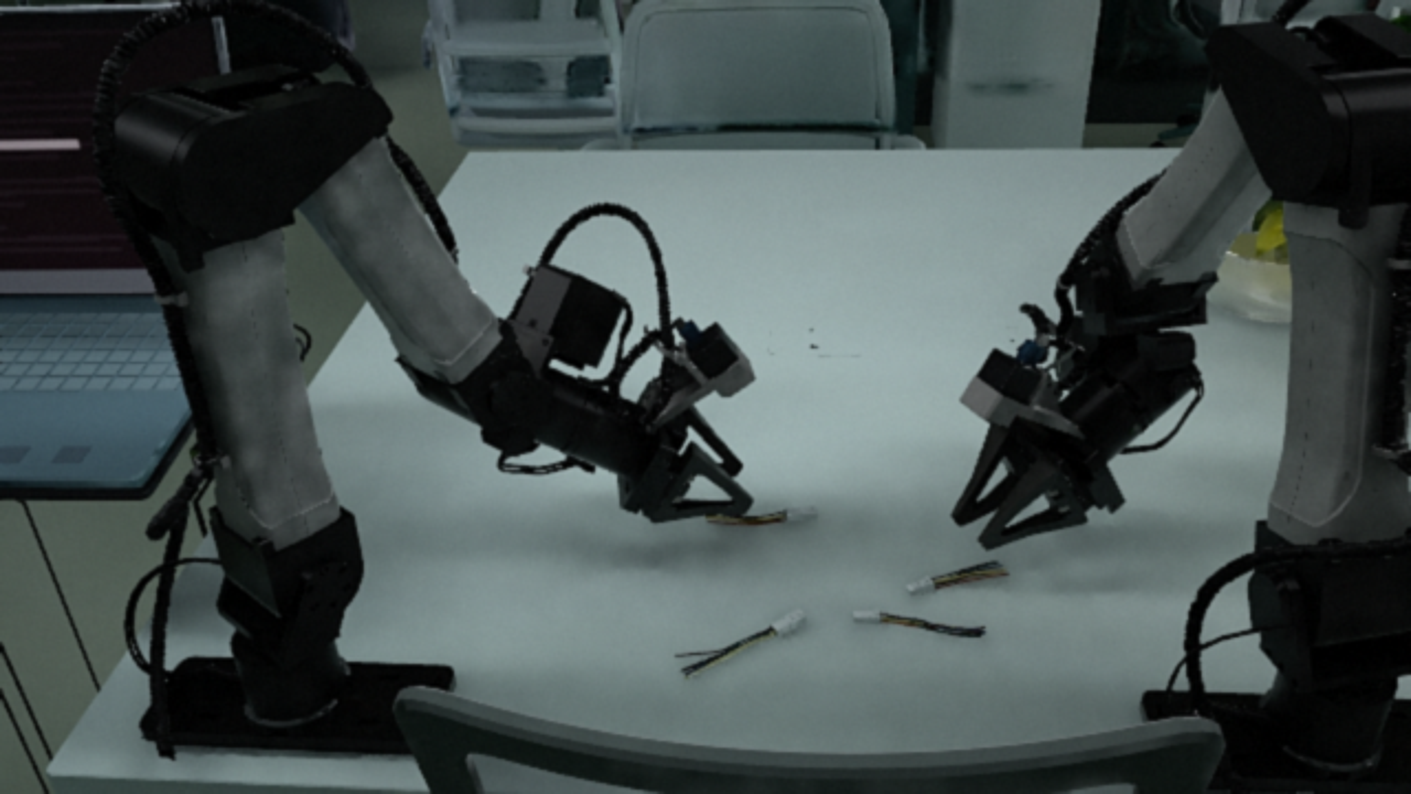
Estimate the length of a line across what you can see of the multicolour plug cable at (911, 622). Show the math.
Actual size ≈ 9.4 cm
Opposite edges: (853, 615), (985, 632)
Size in the image = √((985 − 853)² + (632 − 615)²) = 133 px
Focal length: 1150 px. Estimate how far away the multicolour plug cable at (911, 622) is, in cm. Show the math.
Distance = focal length × actual size ÷ size in the image = 1150 × 9.4 ÷ 133 = 81.3 cm
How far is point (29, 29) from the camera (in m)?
0.919
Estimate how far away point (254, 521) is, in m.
0.678
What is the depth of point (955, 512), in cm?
86.6
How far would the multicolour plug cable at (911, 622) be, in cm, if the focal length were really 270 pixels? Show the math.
Distance = focal length × actual size ÷ size in the image = 270 × 9.4 ÷ 133 = 19.1 cm
